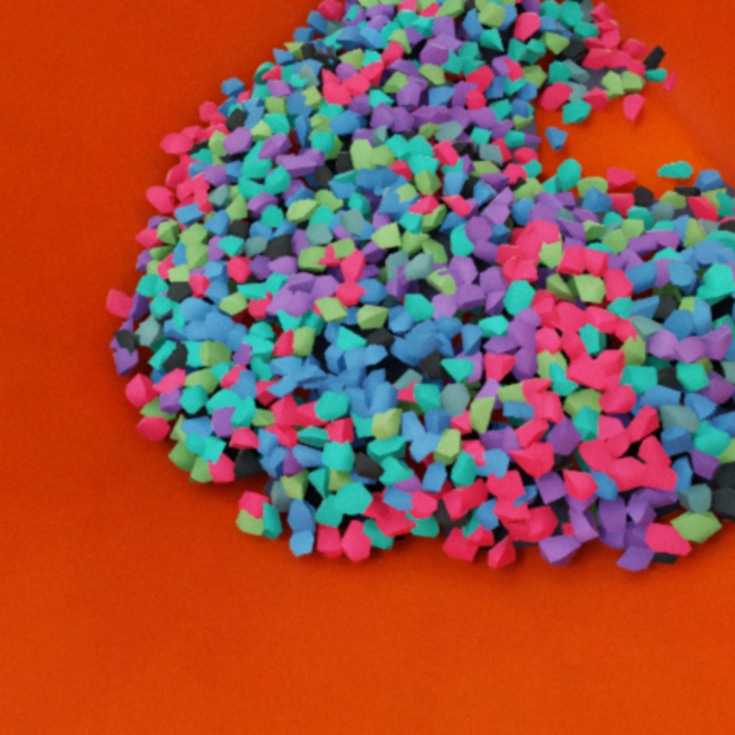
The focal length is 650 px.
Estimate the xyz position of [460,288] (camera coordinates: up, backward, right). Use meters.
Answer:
(0.012, -0.102, 0.014)

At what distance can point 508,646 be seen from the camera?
0.083 m

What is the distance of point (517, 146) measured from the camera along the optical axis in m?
0.118

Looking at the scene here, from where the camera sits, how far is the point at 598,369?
0.095m

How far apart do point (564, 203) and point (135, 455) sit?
8.1cm

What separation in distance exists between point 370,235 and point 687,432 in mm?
55

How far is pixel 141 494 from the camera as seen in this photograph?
0.302 feet

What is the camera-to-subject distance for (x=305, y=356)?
0.106 metres

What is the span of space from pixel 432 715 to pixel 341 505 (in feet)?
0.102

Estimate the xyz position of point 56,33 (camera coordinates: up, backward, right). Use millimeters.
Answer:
(56, -105, -52)

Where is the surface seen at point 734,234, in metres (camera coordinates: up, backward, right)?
(0.021, -0.103, 0.058)

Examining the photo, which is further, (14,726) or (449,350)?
(449,350)

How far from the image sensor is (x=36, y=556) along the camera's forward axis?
73mm

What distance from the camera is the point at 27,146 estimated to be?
0.339 ft

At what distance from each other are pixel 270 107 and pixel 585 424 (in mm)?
77

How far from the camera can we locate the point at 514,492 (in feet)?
0.305

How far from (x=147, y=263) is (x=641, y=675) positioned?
96mm

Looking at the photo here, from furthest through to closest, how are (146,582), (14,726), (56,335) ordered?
1. (56,335)
2. (146,582)
3. (14,726)

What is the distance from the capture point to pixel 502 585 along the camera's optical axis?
0.095m

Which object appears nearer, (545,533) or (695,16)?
(545,533)

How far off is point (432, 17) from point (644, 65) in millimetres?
40

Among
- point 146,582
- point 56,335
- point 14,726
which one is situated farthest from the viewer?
point 56,335

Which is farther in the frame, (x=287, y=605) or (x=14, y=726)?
(x=287, y=605)
